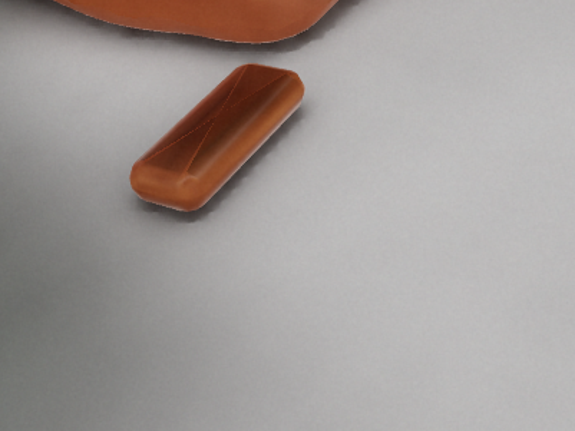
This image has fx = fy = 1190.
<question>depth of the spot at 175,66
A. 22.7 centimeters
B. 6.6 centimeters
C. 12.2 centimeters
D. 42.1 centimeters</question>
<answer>A</answer>
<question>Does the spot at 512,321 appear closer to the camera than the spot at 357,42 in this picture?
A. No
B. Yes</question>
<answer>B</answer>
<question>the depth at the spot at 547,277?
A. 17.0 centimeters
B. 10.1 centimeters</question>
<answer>A</answer>
